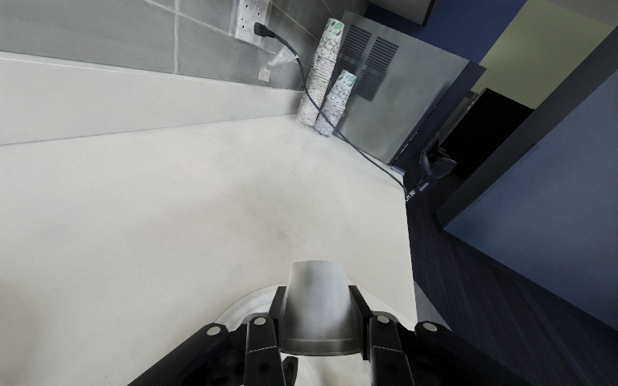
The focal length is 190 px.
Q: please estimate depth for the coffee pod located at (320, 289)
In mm, please. Use a full sentence.
A: As far as I can tell, the coffee pod located at (320, 289) is 109mm from the camera.
Q: how far the spot at (177, 129) from the coffee pod located at (320, 289)
In mm, please. Use a full sentence.
A: The distance from the spot at (177, 129) to the coffee pod located at (320, 289) is 479mm.
Q: So how far away from us is the spot at (45, 158) in this picture in mm? Use a full sentence.
A: The spot at (45, 158) has a depth from the camera of 253mm.
